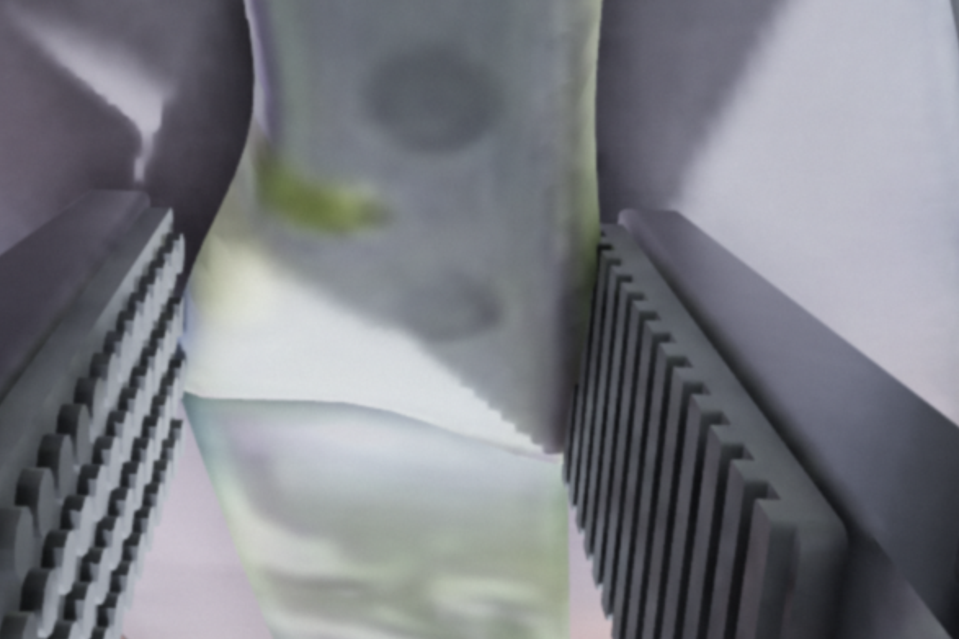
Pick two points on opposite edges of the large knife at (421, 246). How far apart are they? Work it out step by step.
Actual size: about 2.9 cm
Edge pixels: (200, 246), (595, 246)
Size in pixels = 595 - 200 = 395 px
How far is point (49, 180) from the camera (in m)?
0.12
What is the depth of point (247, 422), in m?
0.12
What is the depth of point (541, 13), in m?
0.08
